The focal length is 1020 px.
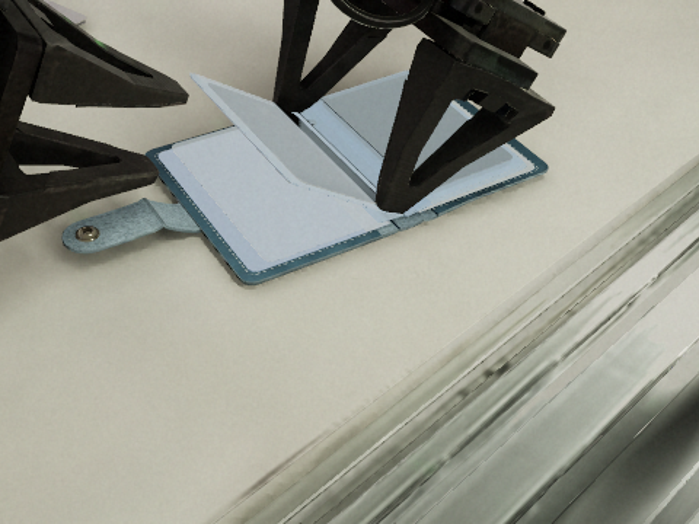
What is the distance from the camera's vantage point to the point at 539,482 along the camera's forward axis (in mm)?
325

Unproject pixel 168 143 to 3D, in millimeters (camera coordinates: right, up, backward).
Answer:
(-86, 56, -485)

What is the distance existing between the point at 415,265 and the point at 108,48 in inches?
5.84

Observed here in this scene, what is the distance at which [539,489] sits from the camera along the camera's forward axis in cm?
32.3

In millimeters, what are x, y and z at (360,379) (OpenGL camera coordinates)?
(4, -43, -375)

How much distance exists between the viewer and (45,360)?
0.379 m

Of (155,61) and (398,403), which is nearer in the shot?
(398,403)

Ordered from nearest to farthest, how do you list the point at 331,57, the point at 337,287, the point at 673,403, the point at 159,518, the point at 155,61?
the point at 159,518
the point at 673,403
the point at 337,287
the point at 331,57
the point at 155,61

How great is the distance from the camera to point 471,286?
41.4cm

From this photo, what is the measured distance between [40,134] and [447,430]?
0.194 m

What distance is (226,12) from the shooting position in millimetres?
584

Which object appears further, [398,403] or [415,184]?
[415,184]

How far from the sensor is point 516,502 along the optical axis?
12.55 inches

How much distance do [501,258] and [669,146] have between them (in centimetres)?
12.5

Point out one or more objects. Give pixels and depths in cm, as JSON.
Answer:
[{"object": "blue card holder", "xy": [252, 197], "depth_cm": 44.3}]

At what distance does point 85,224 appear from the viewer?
42.1cm

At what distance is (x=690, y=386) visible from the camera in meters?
0.357

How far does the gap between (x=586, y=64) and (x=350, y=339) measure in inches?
9.71
